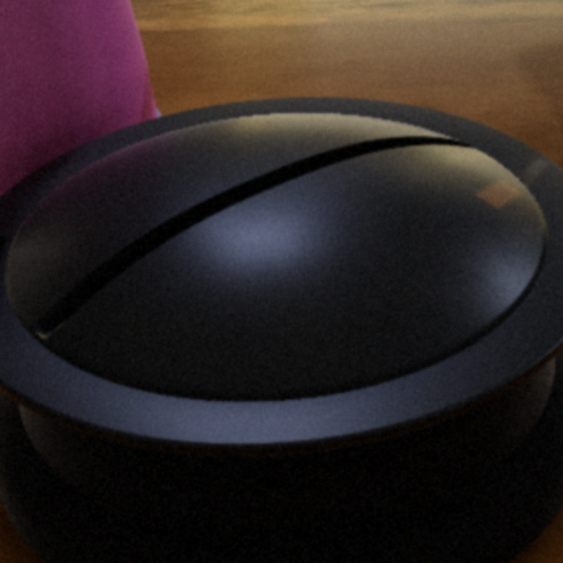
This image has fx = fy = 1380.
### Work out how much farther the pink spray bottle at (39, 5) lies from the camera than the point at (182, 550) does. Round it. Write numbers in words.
Eight centimetres

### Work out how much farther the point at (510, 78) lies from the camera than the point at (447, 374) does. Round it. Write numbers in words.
Twenty-one centimetres

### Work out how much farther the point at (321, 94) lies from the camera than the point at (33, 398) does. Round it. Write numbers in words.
Twenty-one centimetres

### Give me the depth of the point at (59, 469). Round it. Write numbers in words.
Twenty-eight centimetres

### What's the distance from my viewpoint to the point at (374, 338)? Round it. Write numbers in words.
Twenty-five centimetres

